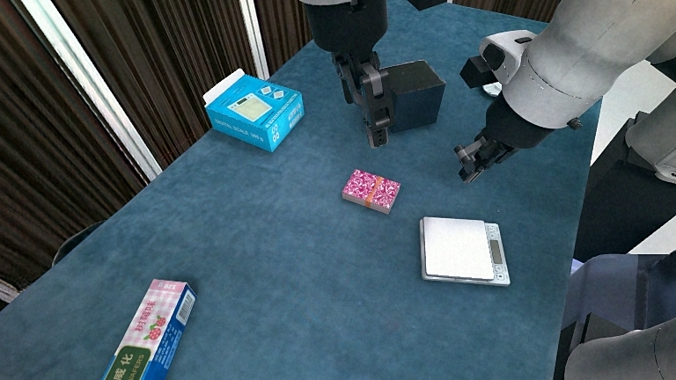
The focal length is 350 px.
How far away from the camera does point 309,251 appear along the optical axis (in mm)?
564

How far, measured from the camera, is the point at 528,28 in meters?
0.96

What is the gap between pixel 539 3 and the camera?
4.969 ft

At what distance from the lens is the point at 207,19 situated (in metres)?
1.00

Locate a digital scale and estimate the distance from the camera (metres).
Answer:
(453, 239), 0.545 metres

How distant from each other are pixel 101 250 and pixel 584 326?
2.427 ft

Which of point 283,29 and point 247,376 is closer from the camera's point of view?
point 247,376

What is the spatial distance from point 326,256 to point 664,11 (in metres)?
0.46

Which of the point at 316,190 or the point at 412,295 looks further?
the point at 316,190

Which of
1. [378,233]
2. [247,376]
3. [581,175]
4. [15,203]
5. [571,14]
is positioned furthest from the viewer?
[15,203]

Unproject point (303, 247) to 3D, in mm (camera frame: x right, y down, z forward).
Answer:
(-56, 94, 568)

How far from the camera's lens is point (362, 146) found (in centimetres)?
70.6

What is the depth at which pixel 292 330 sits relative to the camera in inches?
19.23

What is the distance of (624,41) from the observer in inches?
10.94

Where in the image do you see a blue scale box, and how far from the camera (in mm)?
[246, 105], 708 mm

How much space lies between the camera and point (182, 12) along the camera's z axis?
93.0 centimetres

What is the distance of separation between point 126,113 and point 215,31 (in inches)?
13.72

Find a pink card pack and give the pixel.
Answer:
(363,193)

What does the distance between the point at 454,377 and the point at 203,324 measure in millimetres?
347

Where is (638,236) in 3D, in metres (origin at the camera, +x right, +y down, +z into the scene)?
(0.644, 0.099, 0.749)
